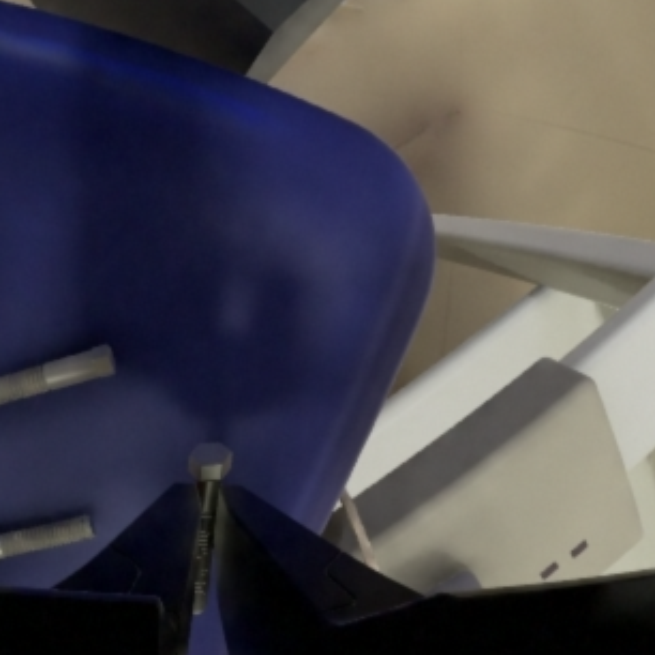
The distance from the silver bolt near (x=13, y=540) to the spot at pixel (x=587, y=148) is 101.6 centimeters.
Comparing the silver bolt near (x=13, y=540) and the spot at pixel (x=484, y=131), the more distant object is the spot at pixel (x=484, y=131).
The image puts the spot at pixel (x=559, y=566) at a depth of 22.5 centimeters.
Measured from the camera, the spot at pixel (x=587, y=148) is 93.4 centimeters away.
